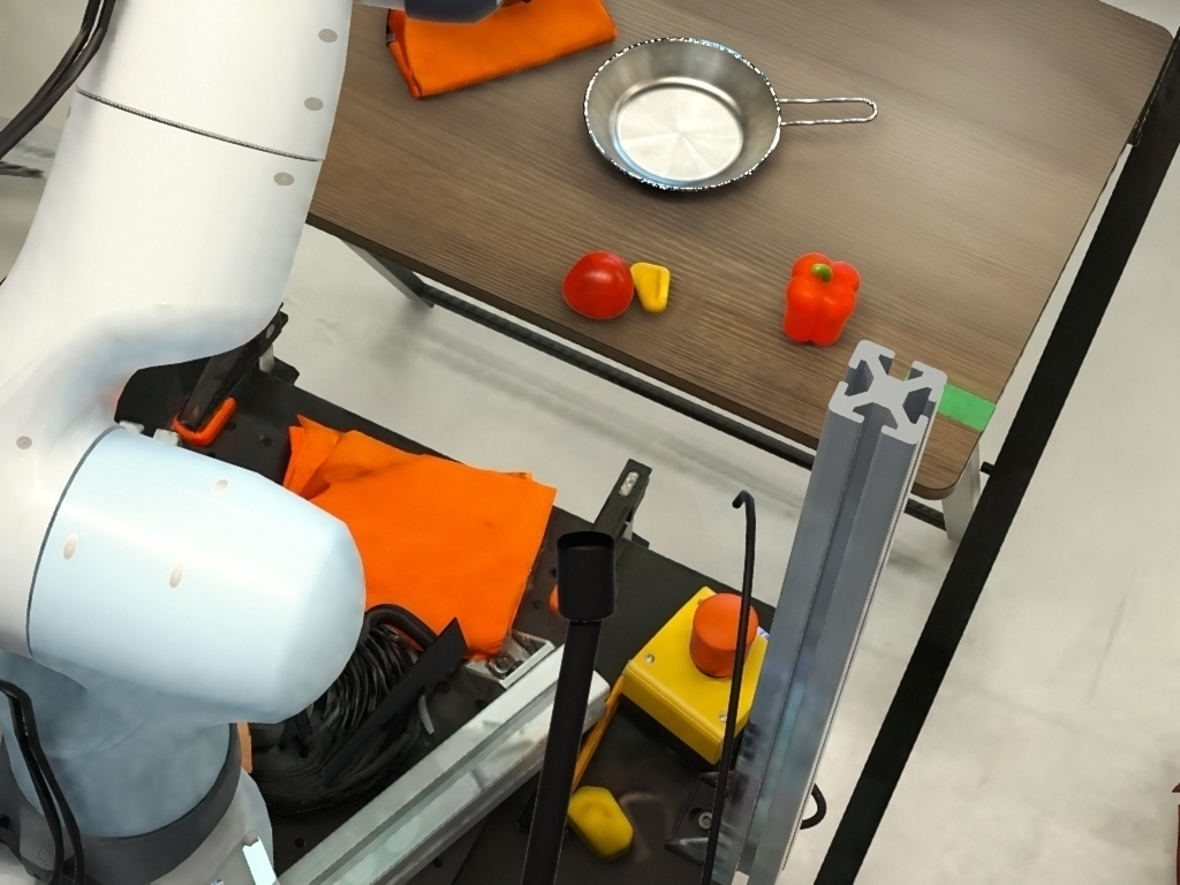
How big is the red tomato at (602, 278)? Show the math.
Actual size ≈ 4.5 cm
Endpoints: (585, 315), (615, 254)
Size in the image = sqrt((615 - 585)^2 + (315 - 254)^2) = 68 px
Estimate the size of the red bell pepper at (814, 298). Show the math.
Actual size ≈ 4.5 cm
Endpoints: (786, 291), (853, 309)
Size in the image = sqrt((853 - 786)^2 + (309 - 291)^2) = 69 px
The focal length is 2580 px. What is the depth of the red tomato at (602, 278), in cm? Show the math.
Depth = focal length * actual size / size in the image = 2580 * 4.5 / 68 = 170.7 cm
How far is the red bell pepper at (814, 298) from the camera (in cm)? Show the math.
Depth = focal length * actual size / size in the image = 2580 * 4.5 / 69 = 168.3 cm
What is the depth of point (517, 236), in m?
1.742
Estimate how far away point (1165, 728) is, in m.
2.368
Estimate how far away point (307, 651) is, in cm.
109.4
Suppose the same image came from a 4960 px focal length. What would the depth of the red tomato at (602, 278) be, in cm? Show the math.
Depth = focal length * actual size / size in the image = 4960 * 4.5 / 68 = 328.2 cm
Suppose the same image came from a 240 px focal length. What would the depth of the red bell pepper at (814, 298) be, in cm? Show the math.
Depth = focal length * actual size / size in the image = 240 * 4.5 / 69 = 15.7 cm
